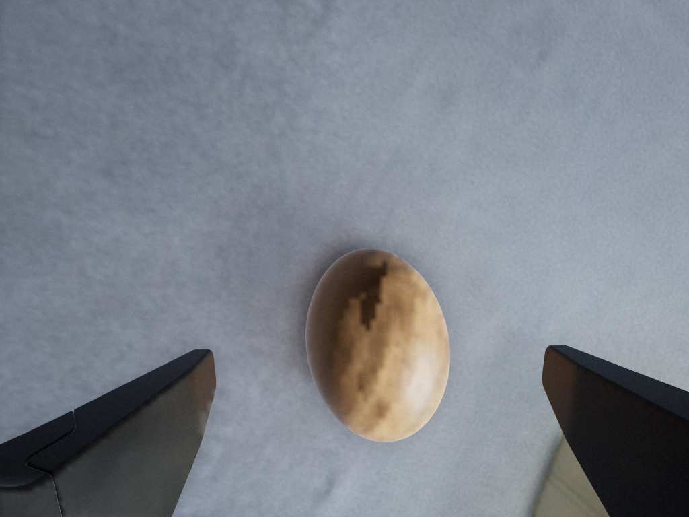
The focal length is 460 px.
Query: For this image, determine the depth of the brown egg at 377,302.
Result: 12.1 cm.
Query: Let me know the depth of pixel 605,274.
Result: 19.9 cm.
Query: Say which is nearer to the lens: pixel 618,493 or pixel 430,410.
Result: Pixel 618,493.
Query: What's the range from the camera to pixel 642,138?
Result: 19.1 cm.
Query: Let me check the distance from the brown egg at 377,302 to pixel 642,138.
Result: 14.8 cm.
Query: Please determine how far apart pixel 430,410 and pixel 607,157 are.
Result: 13.1 cm.
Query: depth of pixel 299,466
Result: 16.7 cm.
